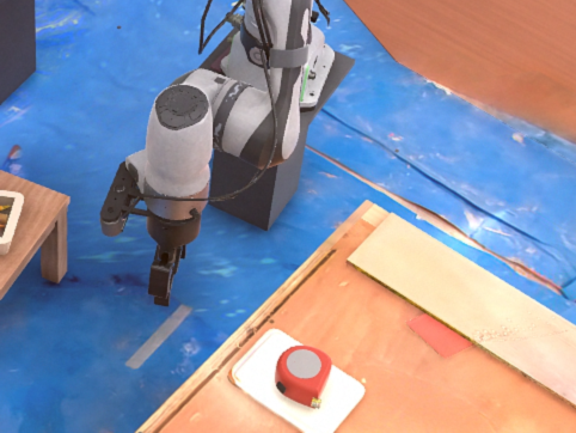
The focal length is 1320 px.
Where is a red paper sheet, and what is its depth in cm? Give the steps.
Pixel: (433, 336)
Endpoints: (409, 320), (459, 351)
Apparent span = √((459 - 409)² + (351 - 320)²) = 59 px
Physical span ≈ 9.1 cm
Depth = focal length · physical span / apparent span = 1320 · 9.1 / 59 = 203.6 cm
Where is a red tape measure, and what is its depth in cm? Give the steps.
Pixel: (306, 364)
Endpoints: (293, 400), (310, 345)
Apparent span = √((310 - 293)² + (400 - 345)²) = 58 px
Physical span ≈ 8.1 cm
Depth = focal length · physical span / apparent span = 1320 · 8.1 / 58 = 184.3 cm
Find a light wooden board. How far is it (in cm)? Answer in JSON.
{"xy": [426, 262], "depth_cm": 211.2}
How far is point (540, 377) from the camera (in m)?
1.99
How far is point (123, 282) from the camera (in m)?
2.41
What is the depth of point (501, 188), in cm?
274.5
